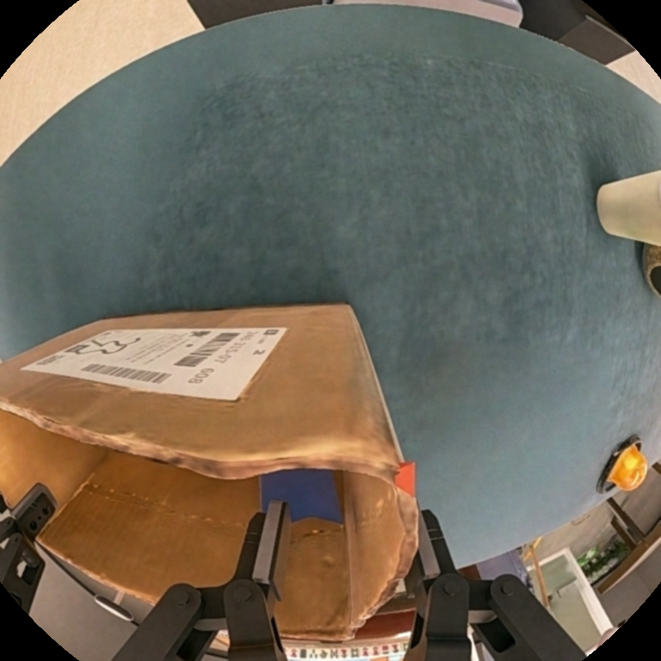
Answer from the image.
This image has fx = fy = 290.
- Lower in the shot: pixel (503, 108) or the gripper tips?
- The gripper tips
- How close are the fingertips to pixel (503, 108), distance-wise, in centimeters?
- 29.7 centimeters
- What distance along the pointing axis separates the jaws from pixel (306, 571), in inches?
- 0.4 inches
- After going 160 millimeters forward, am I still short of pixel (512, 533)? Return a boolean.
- False
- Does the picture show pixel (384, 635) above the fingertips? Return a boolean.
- False
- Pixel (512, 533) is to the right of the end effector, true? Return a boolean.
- True
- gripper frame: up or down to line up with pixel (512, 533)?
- Down
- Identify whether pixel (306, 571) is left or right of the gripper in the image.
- Left
